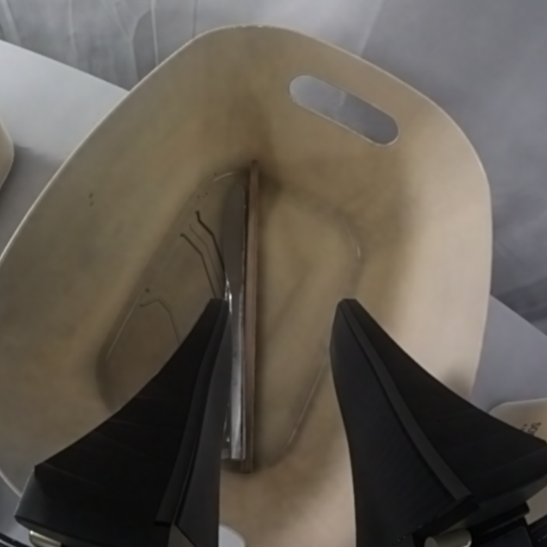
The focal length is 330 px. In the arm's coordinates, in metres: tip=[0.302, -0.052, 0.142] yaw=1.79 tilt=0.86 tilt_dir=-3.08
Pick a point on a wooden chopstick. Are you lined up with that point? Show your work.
Wooden chopstick: pixel (249, 369)
Spot straight below the gripper: (231, 348)
Offset right in the picture ≈ 0.011 m
Offset up in the picture ≈ -0.015 m
Picture right, in the arm's axes = (cos(yaw), sin(yaw)) = (cos(1.79), sin(1.79)) = (-0.217, 0.976)
Picture up, in the arm's axes = (-sin(yaw), cos(yaw)) = (-0.976, -0.217)
Move = offset right * picture right + offset up * picture up = 0.011 * (-0.217, 0.976) + (-0.015) * (-0.976, -0.217) = (0.012, 0.014) m
Target = tip + move = (0.302, -0.052) + (0.012, 0.014) = (0.314, -0.038) m
Length of the move = sqrt(0.012^2 + 0.014^2) = 0.018 m
Lined up (within 0.02 m)? 0.018 < 0.02, so yes
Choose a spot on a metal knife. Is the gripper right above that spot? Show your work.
Metal knife: pixel (236, 249)
Spot straight below the gripper: (231, 348)
Offset right in the picture ≈ 0.002 m
Offset up in the picture ≈ 0.073 m
Picture right, in the arm's axes = (cos(yaw), sin(yaw)) = (cos(1.79), sin(1.79)) = (-0.217, 0.976)
Picture up, in the arm's axes = (-sin(yaw), cos(yaw)) = (-0.976, -0.217)
Move = offset right * picture right + offset up * picture up = 0.002 * (-0.217, 0.976) + 0.073 * (-0.976, -0.217) = (-0.072, -0.014) m
Target = tip + move = (0.302, -0.052) + (-0.072, -0.014) = (0.230, -0.066) m
Length of the move = sqrt((-0.072)^2 + (-0.014)^2) = 0.073 m
Lined up (within 0.02 m)? 0.073 >= 0.02, so no
